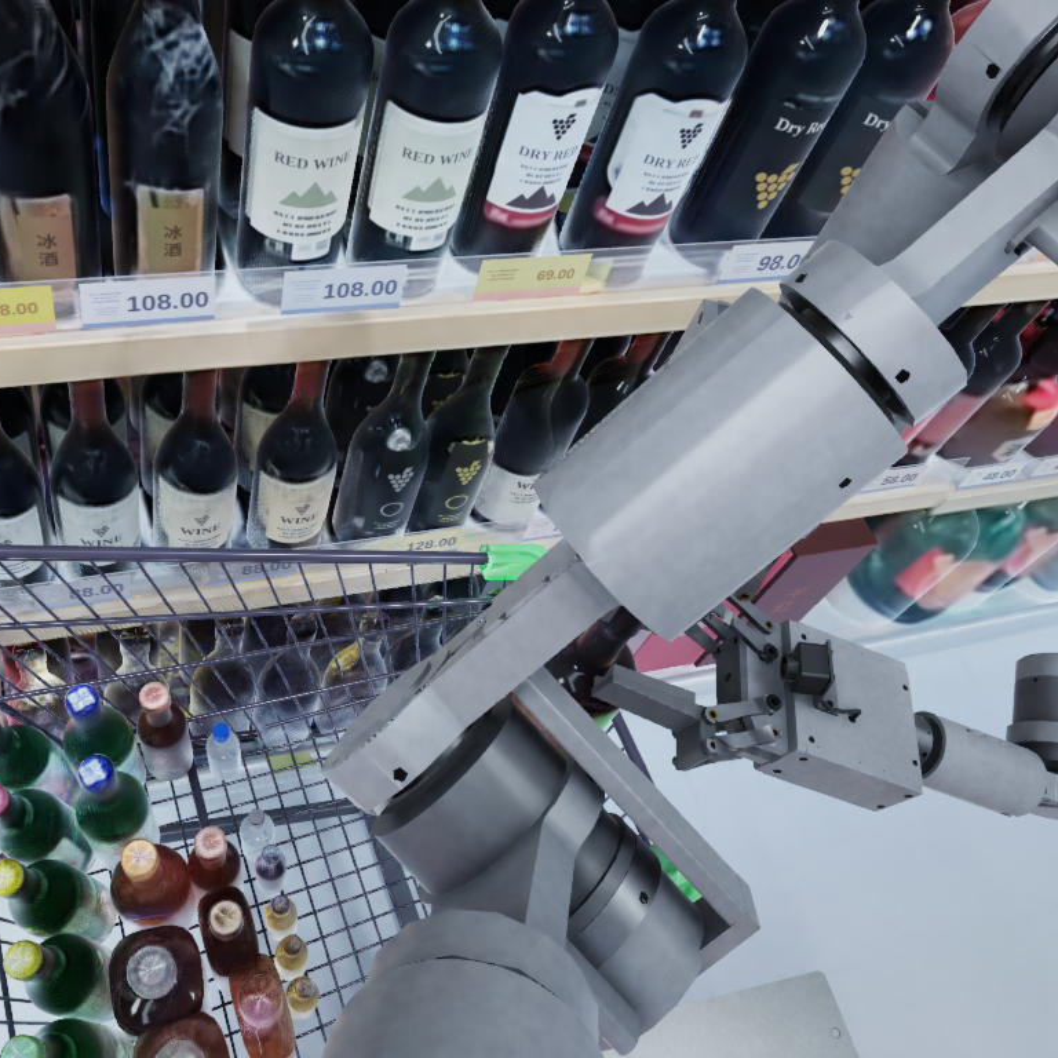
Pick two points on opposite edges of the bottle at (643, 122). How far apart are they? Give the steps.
True size ≈ 7.5 cm
Edge pixels: (609, 109), (705, 147)
Size in the image = √((705 − 609)² + (147 − 109)²) = 103 px
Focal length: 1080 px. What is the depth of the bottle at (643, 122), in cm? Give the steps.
Distance from the camera = focal length × true size ÷ size in the image = 1080 × 7.5 ÷ 103 = 78.6 cm
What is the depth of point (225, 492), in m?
1.013
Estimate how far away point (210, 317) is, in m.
0.781
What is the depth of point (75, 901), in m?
0.930
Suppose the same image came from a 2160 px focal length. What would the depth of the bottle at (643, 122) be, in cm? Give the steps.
Distance from the camera = focal length × true size ÷ size in the image = 2160 × 7.5 ÷ 103 = 157.3 cm
